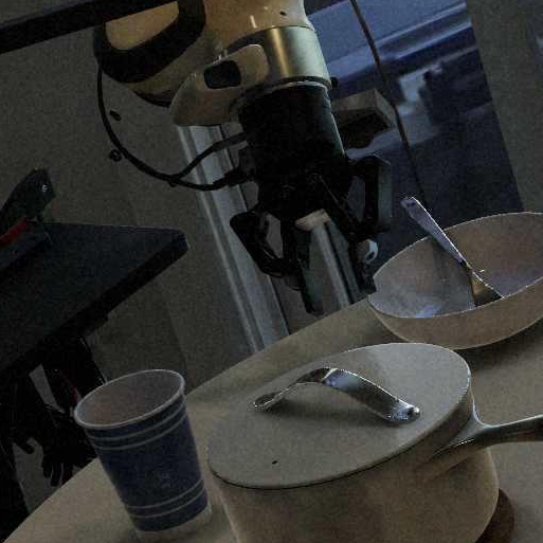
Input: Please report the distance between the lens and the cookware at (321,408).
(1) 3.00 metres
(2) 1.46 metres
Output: 1
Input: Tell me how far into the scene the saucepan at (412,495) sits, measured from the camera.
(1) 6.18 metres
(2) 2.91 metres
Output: 2
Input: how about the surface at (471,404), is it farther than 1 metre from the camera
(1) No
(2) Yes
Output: 2
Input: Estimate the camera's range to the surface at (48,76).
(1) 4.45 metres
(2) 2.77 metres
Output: 1
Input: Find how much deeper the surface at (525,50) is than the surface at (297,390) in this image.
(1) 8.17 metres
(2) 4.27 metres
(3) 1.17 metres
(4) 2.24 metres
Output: 3
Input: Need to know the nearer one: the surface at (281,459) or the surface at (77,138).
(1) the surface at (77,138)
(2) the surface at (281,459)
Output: 2
